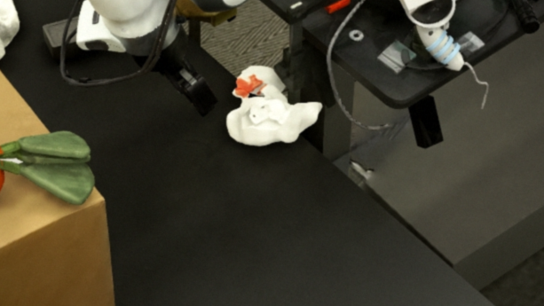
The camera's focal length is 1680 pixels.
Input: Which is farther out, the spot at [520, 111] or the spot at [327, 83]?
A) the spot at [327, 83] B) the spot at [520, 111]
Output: B) the spot at [520, 111]
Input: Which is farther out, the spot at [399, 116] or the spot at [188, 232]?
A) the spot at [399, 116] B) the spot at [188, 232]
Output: A) the spot at [399, 116]
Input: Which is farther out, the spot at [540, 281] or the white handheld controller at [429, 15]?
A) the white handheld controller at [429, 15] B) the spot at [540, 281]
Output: B) the spot at [540, 281]
